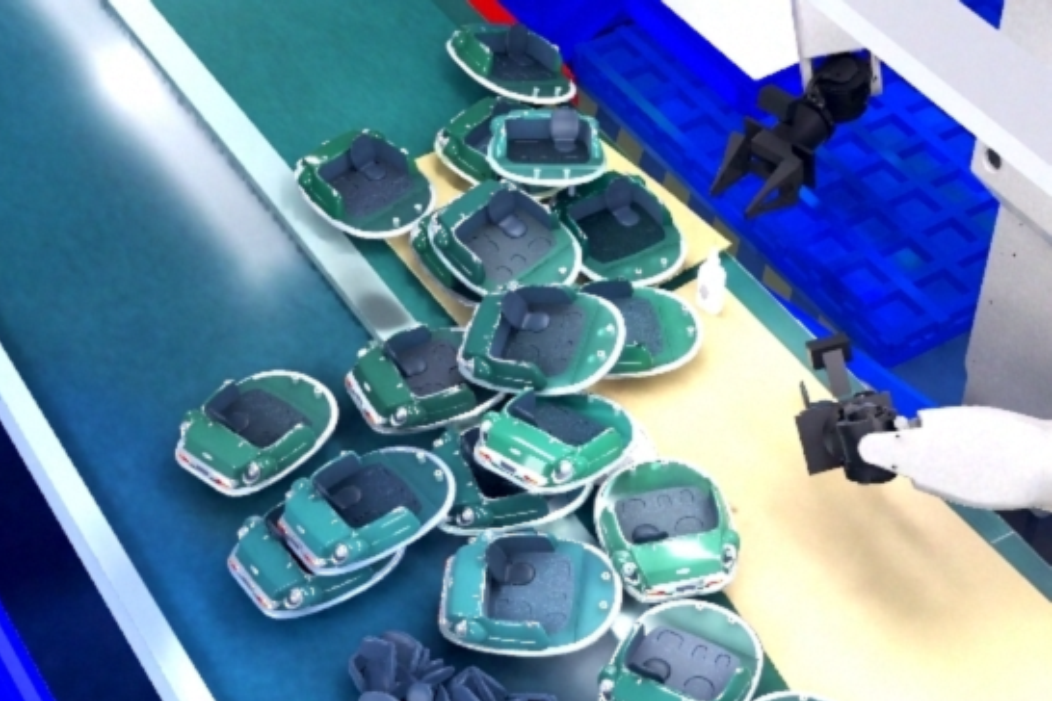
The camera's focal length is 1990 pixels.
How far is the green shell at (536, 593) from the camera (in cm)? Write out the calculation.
Real size: about 19.2 cm
Edge pixels: (441, 593), (622, 593)
Apparent size = 622 - 441 = 181 px
Distance from the camera = focal length * real size / apparent size = 1990 * 19.2 / 181 = 211.1 cm
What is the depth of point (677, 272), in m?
2.48
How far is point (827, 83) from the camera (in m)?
2.40
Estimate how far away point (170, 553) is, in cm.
223.8
